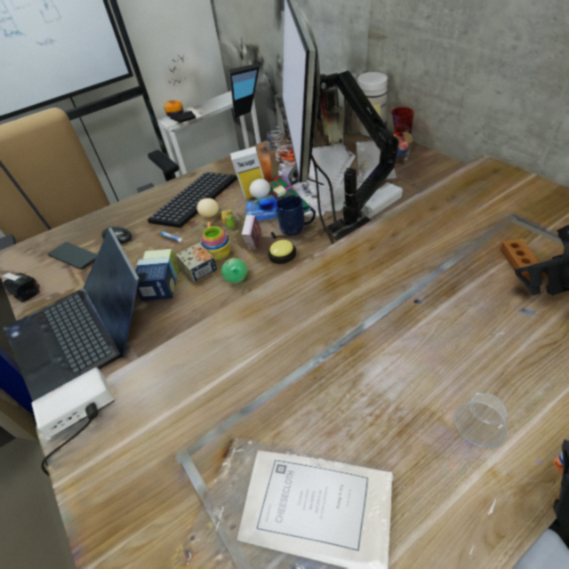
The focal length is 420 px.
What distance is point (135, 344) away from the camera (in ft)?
3.53

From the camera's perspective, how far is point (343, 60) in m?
1.74

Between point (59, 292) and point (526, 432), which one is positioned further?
point (59, 292)

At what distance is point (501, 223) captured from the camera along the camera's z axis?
1149mm

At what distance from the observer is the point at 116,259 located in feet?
3.59

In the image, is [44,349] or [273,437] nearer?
[273,437]

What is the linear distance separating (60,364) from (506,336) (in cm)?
103.8

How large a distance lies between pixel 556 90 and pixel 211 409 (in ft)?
3.97

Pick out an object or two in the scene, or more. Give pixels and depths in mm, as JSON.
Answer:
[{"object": "black laptop", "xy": [95, 341], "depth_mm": 1078}, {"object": "green ball", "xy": [232, 270], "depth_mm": 1146}, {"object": "clear plastic cup", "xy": [487, 428], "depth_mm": 721}, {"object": "white power box", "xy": [77, 392], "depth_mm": 862}, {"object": "sugar carton", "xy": [244, 159], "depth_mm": 1363}]

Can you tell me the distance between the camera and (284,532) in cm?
68.1

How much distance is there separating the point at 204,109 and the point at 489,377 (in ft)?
6.55

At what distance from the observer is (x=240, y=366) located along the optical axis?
91.9 centimetres

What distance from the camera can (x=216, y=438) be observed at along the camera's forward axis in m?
0.81

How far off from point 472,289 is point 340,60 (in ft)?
4.00

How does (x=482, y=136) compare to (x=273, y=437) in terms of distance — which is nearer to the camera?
(x=273, y=437)

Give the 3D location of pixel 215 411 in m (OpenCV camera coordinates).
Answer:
(-0.139, 0.255, 0.851)

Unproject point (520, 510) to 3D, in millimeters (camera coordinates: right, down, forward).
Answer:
(376, 360, 673)

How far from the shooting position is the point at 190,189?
1.51 meters
